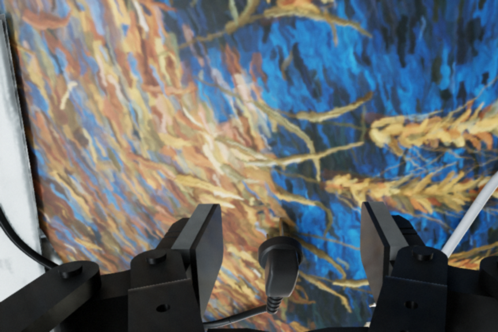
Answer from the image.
How far do I need to slide sideways to line up with the black power cord at (47, 265) in cm? Spell it out.
left by nineteen centimetres
How far forward must the end effector still travel before its fingertips draw even with the black power cord at (47, 265) in cm? Spell it out.
seventeen centimetres
Would you need to slide right to line up with pixel (95, 151)? True or false?
false
Which vertical way does the arm shift, in its camera's picture, to aim straight at the black power cord at (47, 265)?
down
Looking through the gripper camera, what's the vertical distance between the gripper's aim line and the black power cord plug at (288, 259) in cm? Spell it out.
down by eight centimetres
